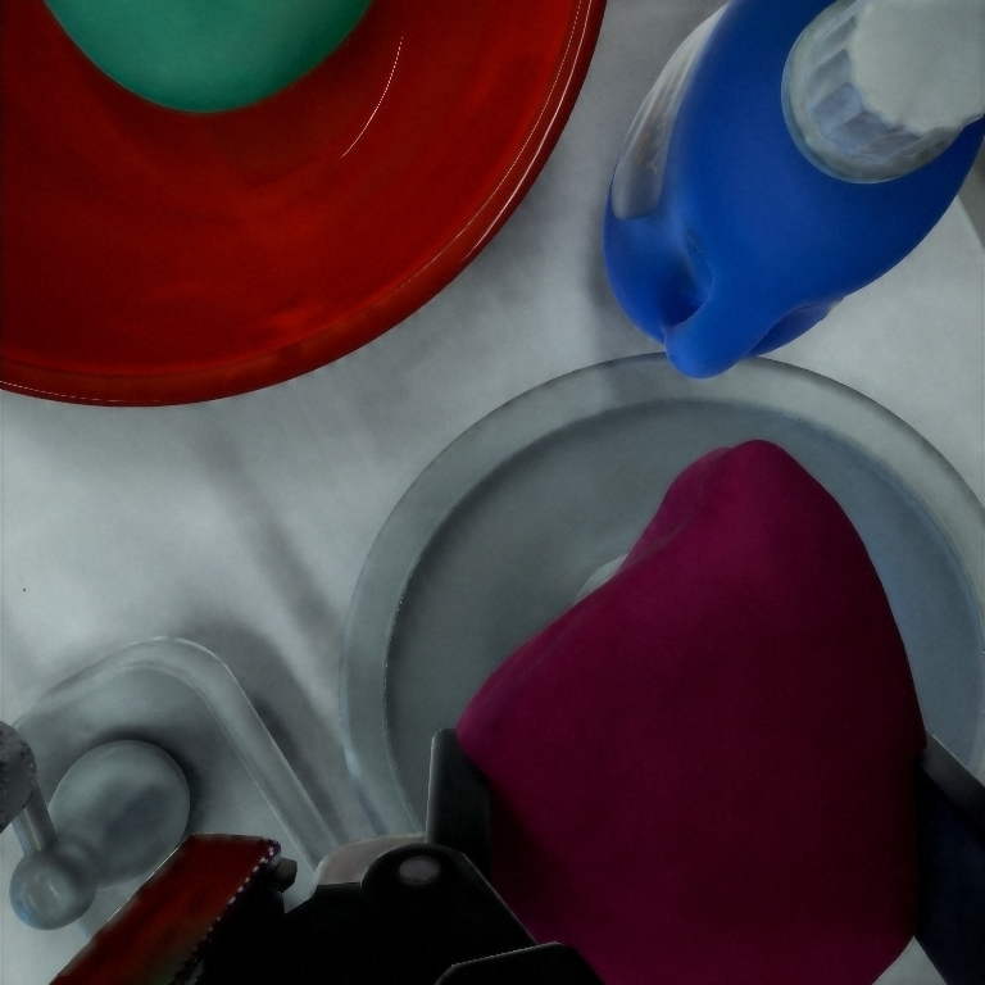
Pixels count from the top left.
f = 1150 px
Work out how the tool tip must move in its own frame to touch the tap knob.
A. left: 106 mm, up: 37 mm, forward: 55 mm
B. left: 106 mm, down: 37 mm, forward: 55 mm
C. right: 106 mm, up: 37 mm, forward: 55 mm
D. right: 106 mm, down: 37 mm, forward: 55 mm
B.
